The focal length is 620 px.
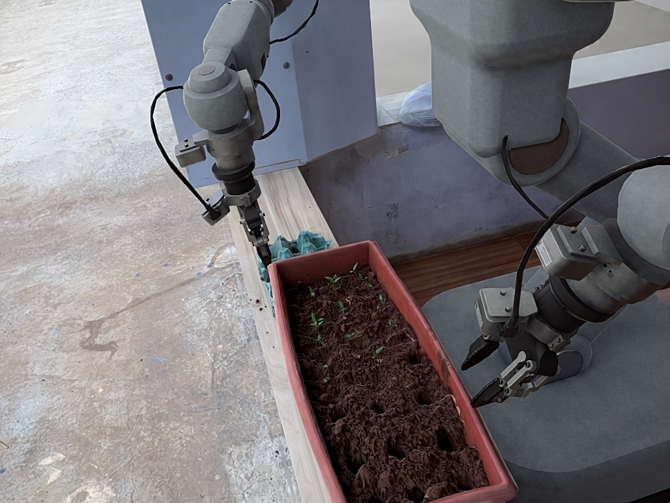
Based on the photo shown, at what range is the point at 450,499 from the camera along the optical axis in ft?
2.077

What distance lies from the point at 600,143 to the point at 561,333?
51.8 centimetres

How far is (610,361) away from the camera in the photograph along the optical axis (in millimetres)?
1279

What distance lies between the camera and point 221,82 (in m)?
0.887

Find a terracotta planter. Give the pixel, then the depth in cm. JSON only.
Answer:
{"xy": [403, 300], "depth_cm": 91.7}

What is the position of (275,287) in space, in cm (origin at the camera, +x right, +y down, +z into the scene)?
(-9.1, 5.6, 95.1)

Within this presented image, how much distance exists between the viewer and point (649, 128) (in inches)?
81.25

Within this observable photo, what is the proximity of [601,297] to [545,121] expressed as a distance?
422 millimetres

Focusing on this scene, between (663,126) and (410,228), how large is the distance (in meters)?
0.914

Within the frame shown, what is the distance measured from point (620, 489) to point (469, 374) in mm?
343

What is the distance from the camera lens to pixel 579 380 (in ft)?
4.094

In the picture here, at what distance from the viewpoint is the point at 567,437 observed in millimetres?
1148

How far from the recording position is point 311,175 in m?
1.843

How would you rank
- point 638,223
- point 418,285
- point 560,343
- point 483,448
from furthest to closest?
point 418,285, point 483,448, point 560,343, point 638,223

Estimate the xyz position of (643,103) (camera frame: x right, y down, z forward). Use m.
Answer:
(0.995, -0.478, 2.006)

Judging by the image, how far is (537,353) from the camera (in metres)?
0.608

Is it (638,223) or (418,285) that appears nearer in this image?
(638,223)
